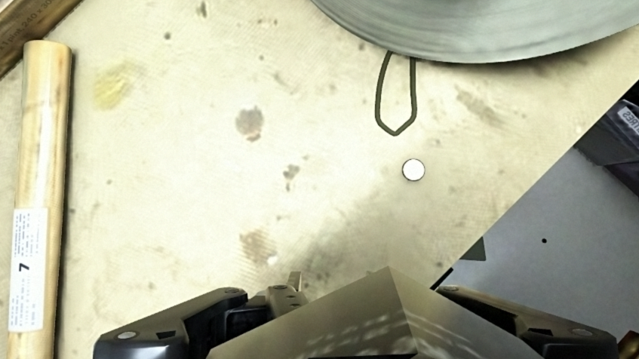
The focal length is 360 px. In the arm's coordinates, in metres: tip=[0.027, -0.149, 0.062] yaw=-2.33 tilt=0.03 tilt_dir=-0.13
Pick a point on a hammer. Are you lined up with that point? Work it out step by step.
Hammer: pixel (32, 183)
Where the gripper would land: (331, 272)
Error right in the image ≈ -0.191 m
Error up in the image ≈ 0.059 m
Image right, in the arm's axes = (cos(yaw), sin(yaw)) = (cos(-2.33), sin(-2.33)) = (-0.688, -0.725)
Image up, in the arm's axes = (-sin(yaw), cos(yaw)) = (0.725, -0.688)
Move = error right × image right + error up × image up = -0.191 × (-0.688, -0.725) + 0.059 × (0.725, -0.688) = (0.174, 0.098) m
Goal = tip + move = (0.027, -0.149) + (0.174, 0.098) = (0.201, -0.051) m
Length of the move = √(0.174² + 0.098²) = 0.200 m
Lined up (within 0.02 m)? 0.200 ≥ 0.02, so no
